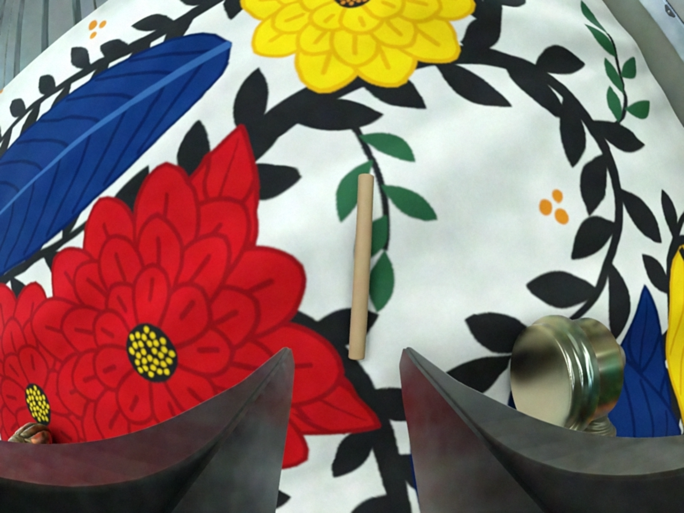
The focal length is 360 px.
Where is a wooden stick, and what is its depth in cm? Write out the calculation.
Position in the image: (358, 337)
Endpoints: (356, 360), (366, 173)
Size in the image = sqrt((366 - 356)^2 + (360 - 173)^2) = 187 px
Real size ≈ 8.9 cm
Distance = focal length * real size / size in the image = 360 * 8.9 / 187 = 17.1 cm
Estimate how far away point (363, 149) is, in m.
0.17
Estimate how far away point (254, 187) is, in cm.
17.6
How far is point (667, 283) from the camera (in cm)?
16.0
